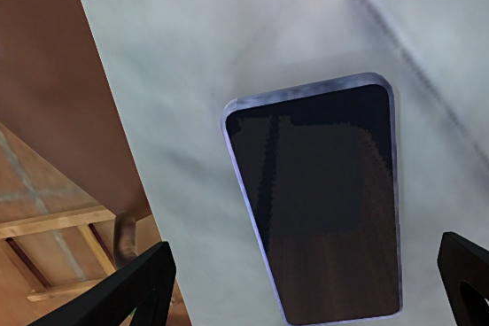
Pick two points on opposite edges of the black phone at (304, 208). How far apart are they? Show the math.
Actual span ≈ 7.6 cm
Edge pixels: (250, 220), (398, 190)
Span in the image = √((398 − 250)² + (220 − 190)²) = 151 px
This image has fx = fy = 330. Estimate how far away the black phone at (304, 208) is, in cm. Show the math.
Distance = focal length × actual span / span in the image = 330 × 7.6 / 151 = 16.6 cm
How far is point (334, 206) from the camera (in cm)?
16.6
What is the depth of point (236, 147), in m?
0.151
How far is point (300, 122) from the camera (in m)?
0.144
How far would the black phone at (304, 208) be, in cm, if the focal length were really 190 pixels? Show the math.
Distance = focal length × actual span / span in the image = 190 × 7.6 / 151 = 9.6 cm
